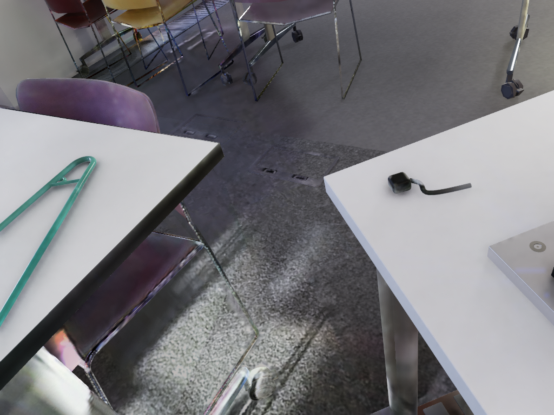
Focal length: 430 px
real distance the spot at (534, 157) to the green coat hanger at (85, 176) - 573 mm
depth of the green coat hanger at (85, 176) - 621 mm
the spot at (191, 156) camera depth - 615 mm
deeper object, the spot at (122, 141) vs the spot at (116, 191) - The spot at (122, 141)
